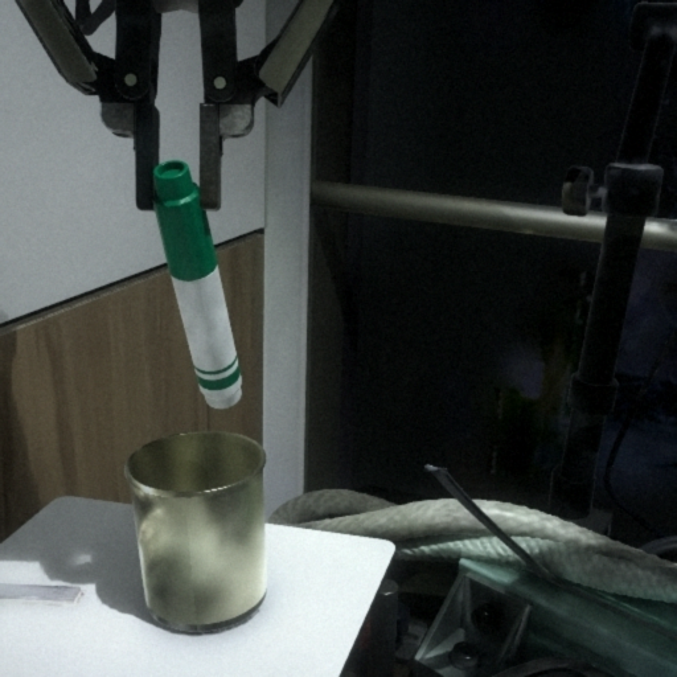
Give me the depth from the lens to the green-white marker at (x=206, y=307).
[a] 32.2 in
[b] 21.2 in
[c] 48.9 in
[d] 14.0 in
[d] 14.0 in
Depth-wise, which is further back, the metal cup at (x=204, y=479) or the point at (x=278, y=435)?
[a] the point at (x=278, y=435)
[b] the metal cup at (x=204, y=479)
[a] the point at (x=278, y=435)
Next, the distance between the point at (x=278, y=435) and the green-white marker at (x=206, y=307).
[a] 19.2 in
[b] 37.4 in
[b] 37.4 in
